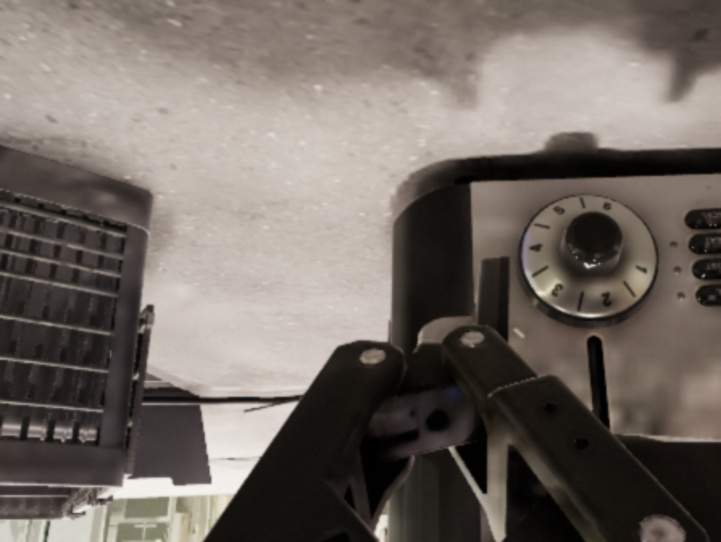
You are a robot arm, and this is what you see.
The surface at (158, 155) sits 27.2 cm from the camera.
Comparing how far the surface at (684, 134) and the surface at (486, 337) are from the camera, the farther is the surface at (684, 134).
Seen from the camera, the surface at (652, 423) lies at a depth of 19.1 cm.
